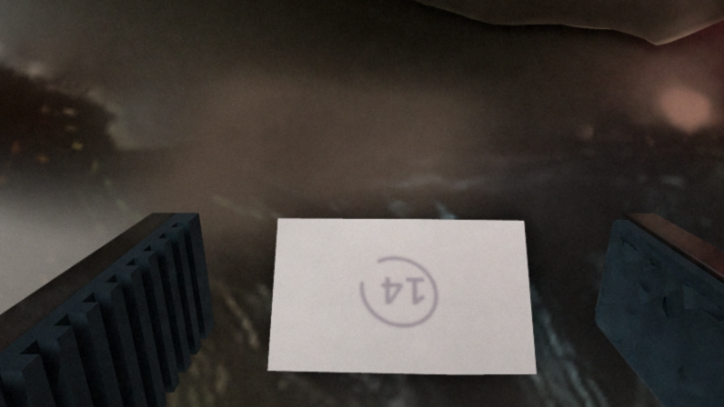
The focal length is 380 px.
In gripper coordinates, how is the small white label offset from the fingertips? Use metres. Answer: Left 0.008 m, down 0.012 m and forward 0.014 m.
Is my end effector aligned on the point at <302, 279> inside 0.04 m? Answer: Yes.
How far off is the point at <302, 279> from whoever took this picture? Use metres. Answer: 0.090 m.
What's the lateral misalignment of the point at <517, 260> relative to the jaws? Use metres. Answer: Right 0.029 m.
